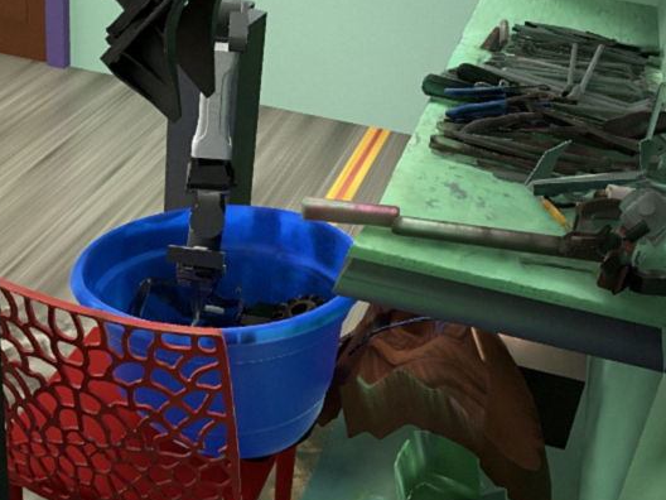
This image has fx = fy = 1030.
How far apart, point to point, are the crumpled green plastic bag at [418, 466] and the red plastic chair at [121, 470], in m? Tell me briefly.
I get 0.55m.
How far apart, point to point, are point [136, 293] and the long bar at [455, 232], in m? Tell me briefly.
I get 0.77m.
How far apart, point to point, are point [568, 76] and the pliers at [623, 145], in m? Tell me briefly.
I get 0.31m.
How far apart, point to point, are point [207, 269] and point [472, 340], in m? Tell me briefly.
I get 0.45m.
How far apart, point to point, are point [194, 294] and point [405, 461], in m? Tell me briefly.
I get 0.54m.
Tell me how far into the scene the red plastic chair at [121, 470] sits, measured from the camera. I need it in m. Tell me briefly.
Roughly 1.67m.
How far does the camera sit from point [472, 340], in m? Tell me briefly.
It's about 1.62m away.
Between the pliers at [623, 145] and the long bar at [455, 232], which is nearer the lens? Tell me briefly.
I'd say the long bar.
